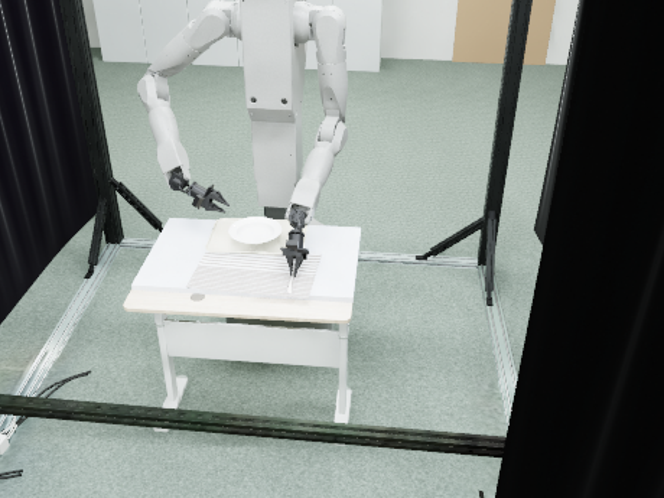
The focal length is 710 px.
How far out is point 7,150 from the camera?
3451 mm

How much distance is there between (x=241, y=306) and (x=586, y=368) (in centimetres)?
132.9

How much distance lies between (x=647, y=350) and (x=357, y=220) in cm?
297.7

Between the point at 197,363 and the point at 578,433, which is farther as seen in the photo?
the point at 197,363

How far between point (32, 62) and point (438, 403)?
2590 mm

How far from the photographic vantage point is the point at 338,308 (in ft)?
8.18

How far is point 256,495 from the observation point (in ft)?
8.61

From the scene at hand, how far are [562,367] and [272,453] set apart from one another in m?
1.58

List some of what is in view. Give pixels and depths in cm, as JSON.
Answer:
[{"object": "white deep plate", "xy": [259, 230], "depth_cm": 287.4}, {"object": "striped placemat", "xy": [270, 270], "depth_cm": 264.6}]

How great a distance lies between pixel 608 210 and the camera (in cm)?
129.9

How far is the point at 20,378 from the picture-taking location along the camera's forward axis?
315.2 cm

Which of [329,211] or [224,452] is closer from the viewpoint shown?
[224,452]

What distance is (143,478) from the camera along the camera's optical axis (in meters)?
2.69

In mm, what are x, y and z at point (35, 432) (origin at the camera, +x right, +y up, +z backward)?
(-1200, -742, -2885)

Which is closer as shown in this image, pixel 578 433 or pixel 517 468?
pixel 578 433

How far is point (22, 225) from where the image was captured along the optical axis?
3629mm

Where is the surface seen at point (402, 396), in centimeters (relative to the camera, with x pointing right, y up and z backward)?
(30.2, -63.5, -306.9)

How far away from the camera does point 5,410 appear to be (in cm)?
194.2
